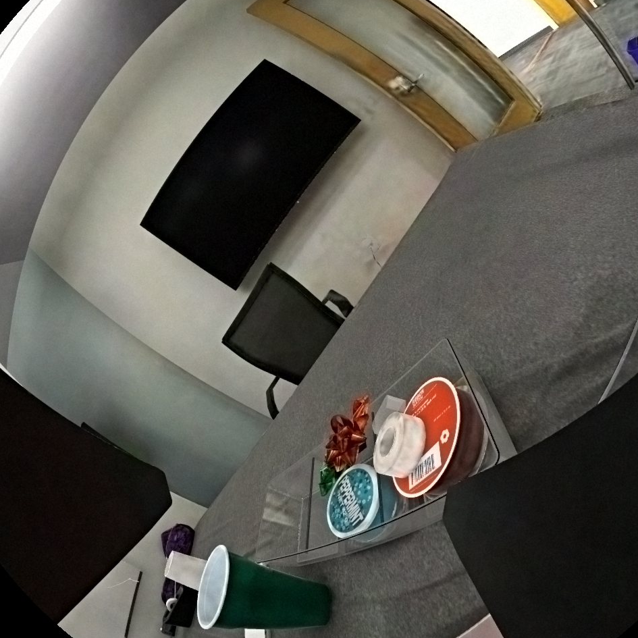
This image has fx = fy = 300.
Give me the direct distance from the chair seen at <262, 326> to point <338, 481>. Give it in metres. Roughly is fine.
1.1 m.

Point <338, 481> closer than 0.4 m to the lens?
Yes.

How long would a straight line from the green cup seen at <251, 601> to point <595, 376> be, in metres? Roughly is fine.
0.3 m.

Depth of point <217, 227> from the viewer, in metres? Roughly is fine.
1.6 m.

